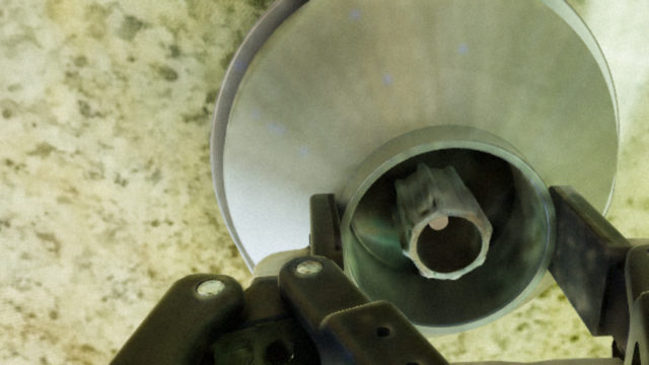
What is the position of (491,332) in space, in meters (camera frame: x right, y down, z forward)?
(0.074, 0.067, 0.275)

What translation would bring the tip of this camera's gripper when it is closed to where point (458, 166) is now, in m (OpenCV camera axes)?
(0.008, -0.014, 0.009)

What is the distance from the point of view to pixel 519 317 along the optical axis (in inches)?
10.71

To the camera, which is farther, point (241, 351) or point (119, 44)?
point (119, 44)

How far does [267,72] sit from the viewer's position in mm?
180

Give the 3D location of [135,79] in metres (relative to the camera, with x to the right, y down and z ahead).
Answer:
(-0.071, -0.038, 0.230)

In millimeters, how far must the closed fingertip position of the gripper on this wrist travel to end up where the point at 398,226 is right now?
11

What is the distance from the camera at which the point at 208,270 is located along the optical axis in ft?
0.856

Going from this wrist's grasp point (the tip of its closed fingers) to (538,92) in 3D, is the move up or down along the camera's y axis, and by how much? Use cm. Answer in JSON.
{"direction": "up", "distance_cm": 3.4}

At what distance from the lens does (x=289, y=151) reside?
0.174 metres

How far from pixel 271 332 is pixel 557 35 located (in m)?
0.120

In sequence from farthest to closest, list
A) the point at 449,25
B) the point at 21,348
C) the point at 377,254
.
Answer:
the point at 21,348 > the point at 377,254 > the point at 449,25

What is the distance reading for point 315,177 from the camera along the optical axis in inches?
6.61

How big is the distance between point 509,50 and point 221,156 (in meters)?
0.097

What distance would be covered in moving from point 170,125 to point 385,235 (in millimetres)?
100

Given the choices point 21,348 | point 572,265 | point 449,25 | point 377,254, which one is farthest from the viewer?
point 21,348

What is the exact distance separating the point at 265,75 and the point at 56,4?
93 mm

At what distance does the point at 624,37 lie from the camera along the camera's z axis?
0.227 m

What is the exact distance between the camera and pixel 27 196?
0.247 metres

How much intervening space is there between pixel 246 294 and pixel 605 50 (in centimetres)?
17.6

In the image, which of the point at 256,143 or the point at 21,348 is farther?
the point at 21,348

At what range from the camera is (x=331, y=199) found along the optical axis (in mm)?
155

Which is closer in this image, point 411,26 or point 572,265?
point 572,265

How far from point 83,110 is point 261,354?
156 mm

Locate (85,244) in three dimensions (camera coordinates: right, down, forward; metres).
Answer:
(-0.099, 0.026, 0.256)

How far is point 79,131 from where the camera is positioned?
0.779 ft

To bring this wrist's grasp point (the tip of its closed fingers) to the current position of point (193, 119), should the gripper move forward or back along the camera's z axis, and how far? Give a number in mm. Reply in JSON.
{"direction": "forward", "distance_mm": 68}
